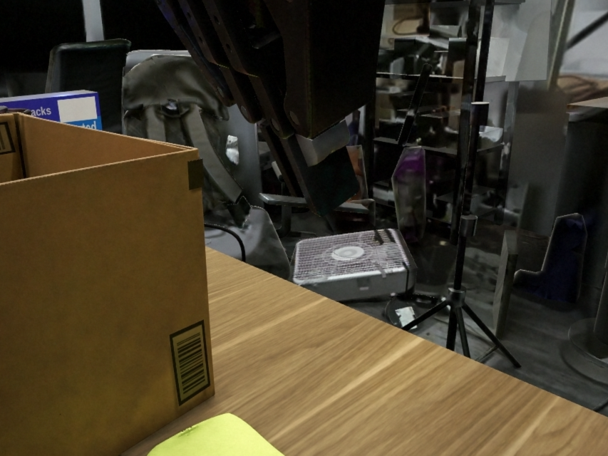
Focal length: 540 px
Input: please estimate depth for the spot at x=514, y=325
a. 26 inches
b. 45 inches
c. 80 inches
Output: c
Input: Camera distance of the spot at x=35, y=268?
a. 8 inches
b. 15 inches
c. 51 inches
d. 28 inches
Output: b
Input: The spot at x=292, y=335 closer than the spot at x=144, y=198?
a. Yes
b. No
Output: b
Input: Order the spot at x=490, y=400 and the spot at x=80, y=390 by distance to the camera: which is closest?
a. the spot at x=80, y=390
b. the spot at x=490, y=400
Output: a
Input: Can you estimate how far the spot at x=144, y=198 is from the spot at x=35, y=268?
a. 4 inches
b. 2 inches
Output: a
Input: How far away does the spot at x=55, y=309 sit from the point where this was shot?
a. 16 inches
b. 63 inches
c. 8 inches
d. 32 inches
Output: a
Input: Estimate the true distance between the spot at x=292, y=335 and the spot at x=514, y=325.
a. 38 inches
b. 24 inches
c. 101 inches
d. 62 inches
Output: d
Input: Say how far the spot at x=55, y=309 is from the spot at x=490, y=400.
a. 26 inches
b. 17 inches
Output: b
